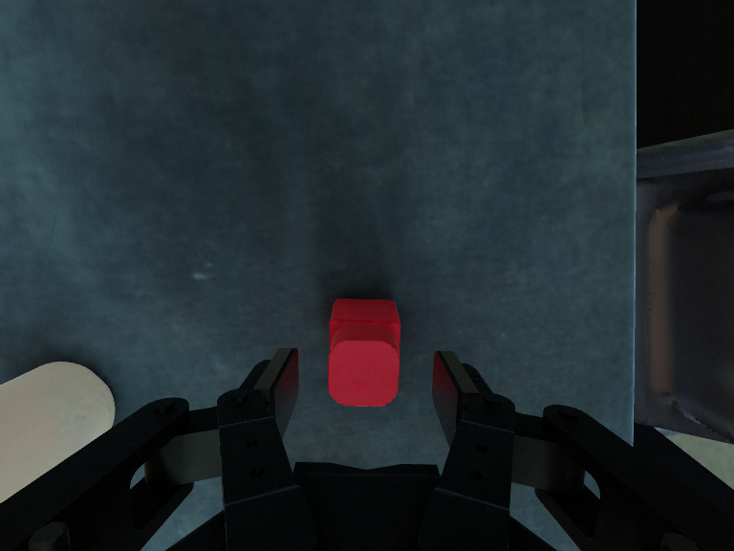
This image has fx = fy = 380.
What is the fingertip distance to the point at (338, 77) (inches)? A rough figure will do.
around 6 inches
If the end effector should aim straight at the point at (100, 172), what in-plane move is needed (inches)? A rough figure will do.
5 inches left, 3 inches up
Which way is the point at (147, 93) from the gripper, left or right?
left
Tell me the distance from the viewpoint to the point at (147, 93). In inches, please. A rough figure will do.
around 7 inches
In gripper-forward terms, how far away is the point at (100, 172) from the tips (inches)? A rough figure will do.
around 2 inches
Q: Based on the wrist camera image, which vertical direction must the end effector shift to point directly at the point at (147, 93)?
up
